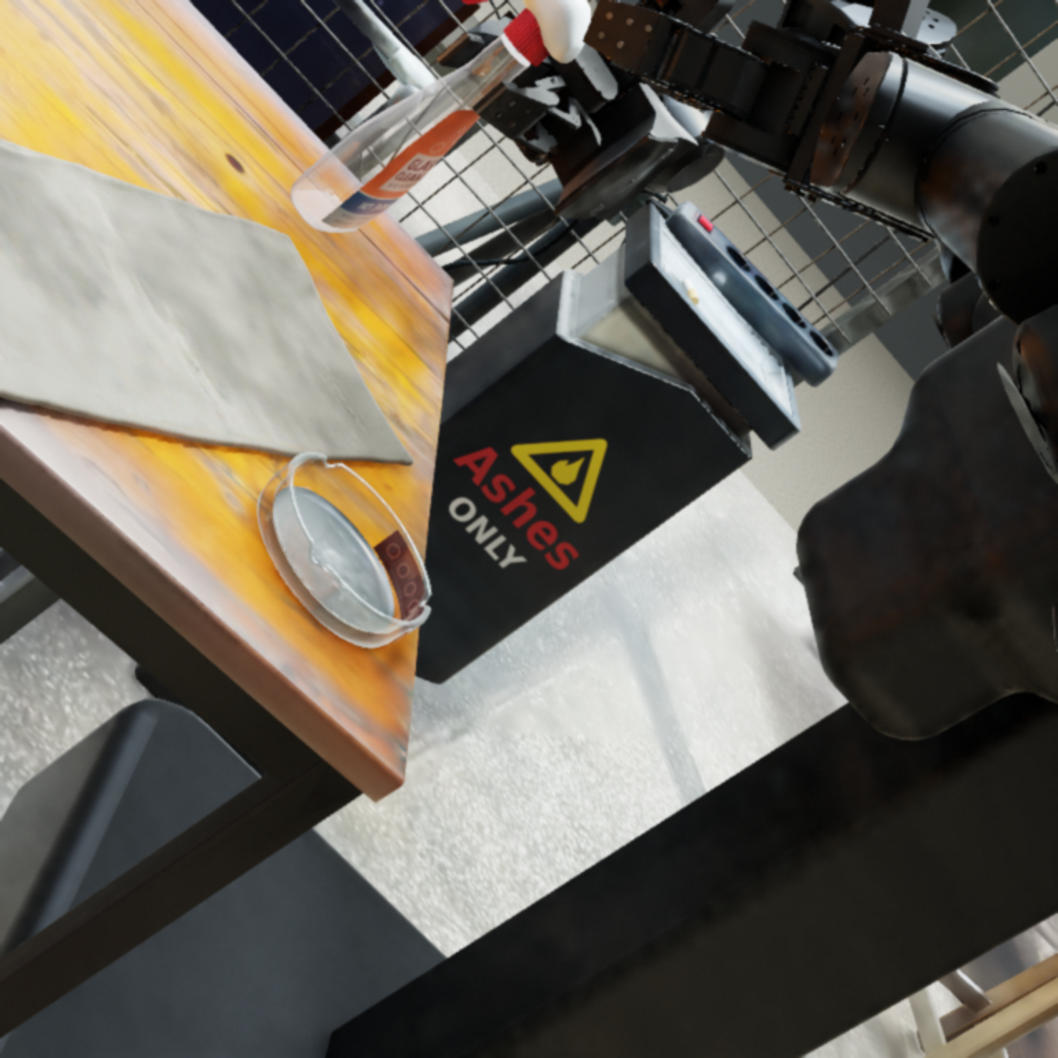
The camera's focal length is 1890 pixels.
Between the black wire mesh fence at pixel (911, 289) and the grey cloth at pixel (150, 299), which is nearer the lens?
The grey cloth
Which sits in front relative to the camera, the clear round ashtray at pixel (321, 565) or the dark grey power strip at pixel (711, 243)?
The clear round ashtray
Distance from the clear round ashtray at pixel (321, 565) to the dark grey power strip at pixel (711, 243) (cm)? Roughly is fine.
About 119 centimeters
wondering how long the dark grey power strip at pixel (711, 243) is
Answer in cm. Roughly is fine.
About 26 centimeters
